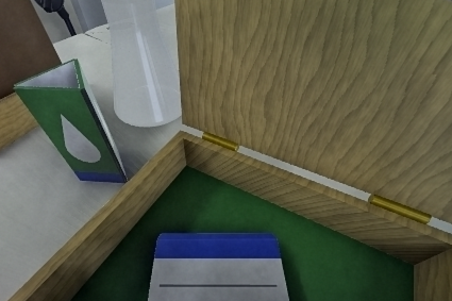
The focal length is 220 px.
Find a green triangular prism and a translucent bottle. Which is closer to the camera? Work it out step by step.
Green triangular prism: pixel (97, 159), depth ≈ 17.9 cm
Translucent bottle: pixel (157, 87), depth ≈ 22.7 cm
Compare the depths: 17.9 < 22.7
Closer to the camera: green triangular prism
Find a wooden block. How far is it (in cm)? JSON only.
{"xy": [6, 124], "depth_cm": 22.6}
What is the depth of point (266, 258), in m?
0.101
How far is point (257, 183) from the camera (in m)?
0.125
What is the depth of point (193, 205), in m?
0.130
